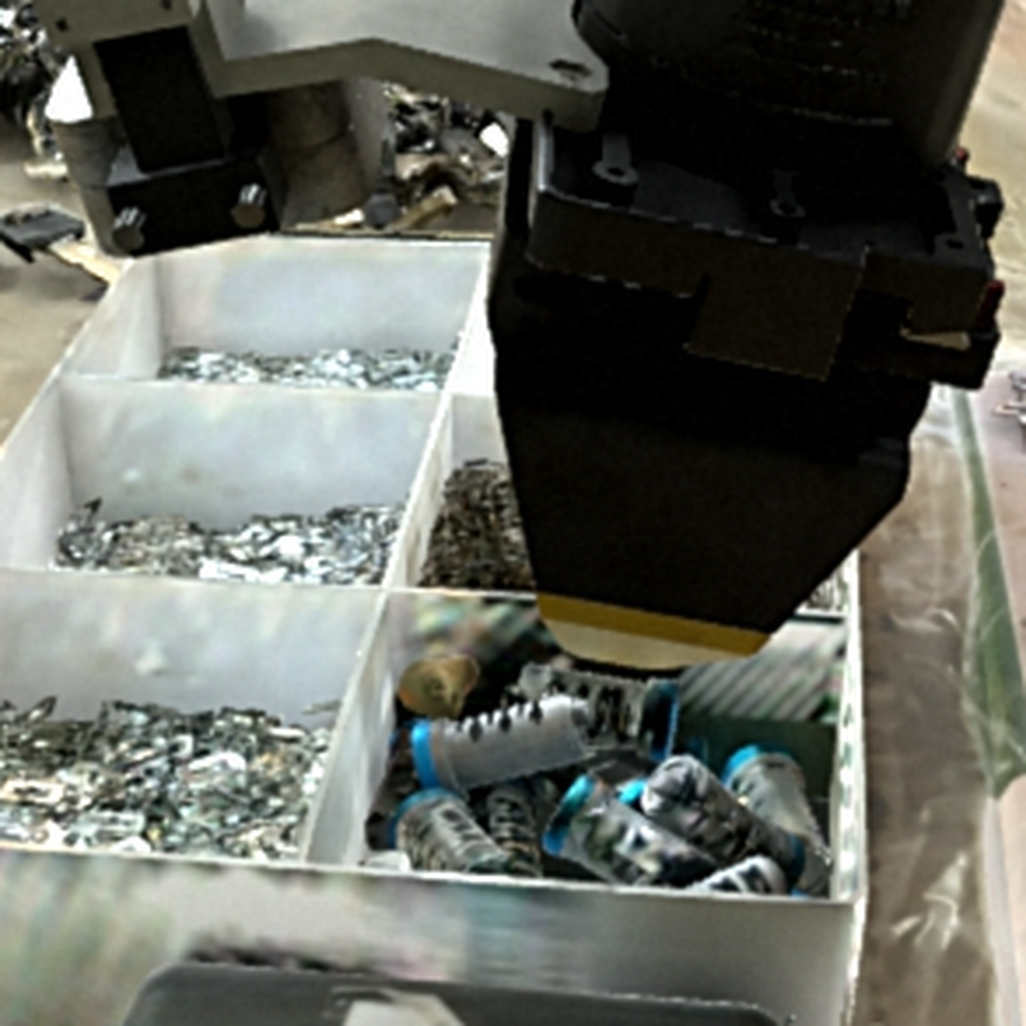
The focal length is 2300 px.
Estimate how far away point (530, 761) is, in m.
0.415
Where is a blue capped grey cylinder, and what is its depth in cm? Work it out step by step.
Position in the image: (491, 758)
Edges: (413, 765), (584, 731)
Size in the image = sqrt((584 - 413)**2 + (765 - 731)**2) = 174 px
Real size ~ 3.1 cm
Distance = focal length * real size / size in the image = 2300 * 3.1 / 174 = 41.0 cm
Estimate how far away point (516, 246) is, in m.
0.308
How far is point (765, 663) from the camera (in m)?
0.433
